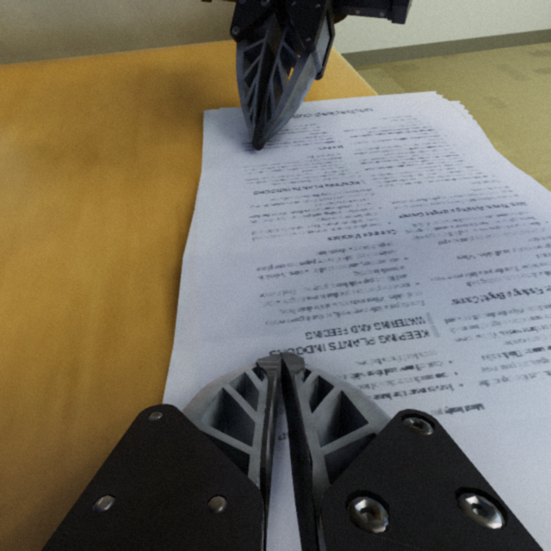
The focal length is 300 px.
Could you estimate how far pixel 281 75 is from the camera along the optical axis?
7.62 inches

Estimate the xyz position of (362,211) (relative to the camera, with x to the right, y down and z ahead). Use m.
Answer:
(0.048, -0.035, 0.166)

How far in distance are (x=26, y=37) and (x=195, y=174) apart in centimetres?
30.5

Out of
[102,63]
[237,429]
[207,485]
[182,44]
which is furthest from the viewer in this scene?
[182,44]

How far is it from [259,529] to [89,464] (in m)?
0.10

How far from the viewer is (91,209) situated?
187 mm

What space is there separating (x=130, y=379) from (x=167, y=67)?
331 millimetres

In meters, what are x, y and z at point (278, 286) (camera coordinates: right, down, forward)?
(0.001, 0.005, 0.141)

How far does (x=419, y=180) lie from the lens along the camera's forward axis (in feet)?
0.61

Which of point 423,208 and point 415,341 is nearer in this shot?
point 415,341

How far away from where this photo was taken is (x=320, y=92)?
27.6 centimetres

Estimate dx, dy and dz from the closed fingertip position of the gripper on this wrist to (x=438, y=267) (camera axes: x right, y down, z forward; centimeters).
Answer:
(7.6, -4.3, 2.4)

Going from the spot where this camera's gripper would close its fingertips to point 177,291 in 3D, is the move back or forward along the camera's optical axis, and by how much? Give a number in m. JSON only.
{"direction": "forward", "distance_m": 0.029}

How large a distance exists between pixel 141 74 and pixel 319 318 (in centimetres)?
32.5

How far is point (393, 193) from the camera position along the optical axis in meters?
0.18

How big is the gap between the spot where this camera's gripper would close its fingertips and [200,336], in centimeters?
3.9

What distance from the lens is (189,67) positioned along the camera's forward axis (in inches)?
12.51

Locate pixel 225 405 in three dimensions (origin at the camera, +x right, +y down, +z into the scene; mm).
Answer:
(-13, 35, 81)

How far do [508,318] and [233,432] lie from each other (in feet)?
0.42

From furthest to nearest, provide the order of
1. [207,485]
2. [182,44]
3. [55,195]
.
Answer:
[182,44], [55,195], [207,485]

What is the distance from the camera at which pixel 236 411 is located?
7.5 cm

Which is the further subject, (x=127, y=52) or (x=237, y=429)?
(x=127, y=52)

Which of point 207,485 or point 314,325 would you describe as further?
point 314,325

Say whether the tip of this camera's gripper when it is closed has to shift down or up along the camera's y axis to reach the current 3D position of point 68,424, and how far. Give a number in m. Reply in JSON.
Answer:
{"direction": "down", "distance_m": 0.018}

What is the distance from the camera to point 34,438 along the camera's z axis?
11.2 centimetres

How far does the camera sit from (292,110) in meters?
0.21

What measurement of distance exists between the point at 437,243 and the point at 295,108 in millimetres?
136
